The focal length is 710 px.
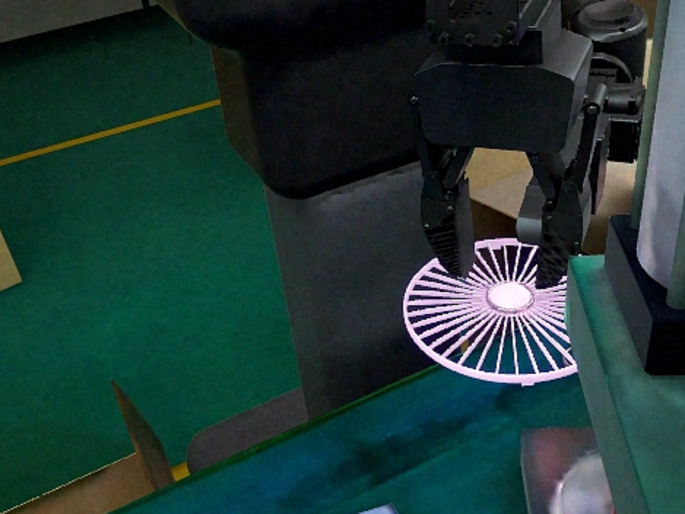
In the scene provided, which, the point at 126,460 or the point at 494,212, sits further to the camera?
the point at 494,212

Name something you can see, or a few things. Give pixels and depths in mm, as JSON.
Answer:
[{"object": "pink fan grille", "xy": [500, 292], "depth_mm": 471}]

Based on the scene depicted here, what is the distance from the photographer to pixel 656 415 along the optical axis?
25.6 cm

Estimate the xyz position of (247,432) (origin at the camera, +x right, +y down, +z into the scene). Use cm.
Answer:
(-16.0, 29.6, 119.3)

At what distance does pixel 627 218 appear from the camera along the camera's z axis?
316mm

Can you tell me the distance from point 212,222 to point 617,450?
6.997 feet

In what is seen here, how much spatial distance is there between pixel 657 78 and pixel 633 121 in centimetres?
36.6

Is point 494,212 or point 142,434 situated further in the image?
point 494,212

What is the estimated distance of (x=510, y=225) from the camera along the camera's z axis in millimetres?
1121

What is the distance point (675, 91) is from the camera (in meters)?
0.240

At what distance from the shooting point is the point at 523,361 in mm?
537

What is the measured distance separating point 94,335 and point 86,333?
0.025m

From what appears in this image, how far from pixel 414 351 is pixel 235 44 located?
41.2 centimetres

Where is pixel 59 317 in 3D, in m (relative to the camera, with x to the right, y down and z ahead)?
(-0.786, 0.168, 1.966)

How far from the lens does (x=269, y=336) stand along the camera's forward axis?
1794 millimetres

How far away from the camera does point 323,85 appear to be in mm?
583

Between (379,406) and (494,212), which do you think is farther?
(494,212)

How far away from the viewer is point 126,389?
1687 mm
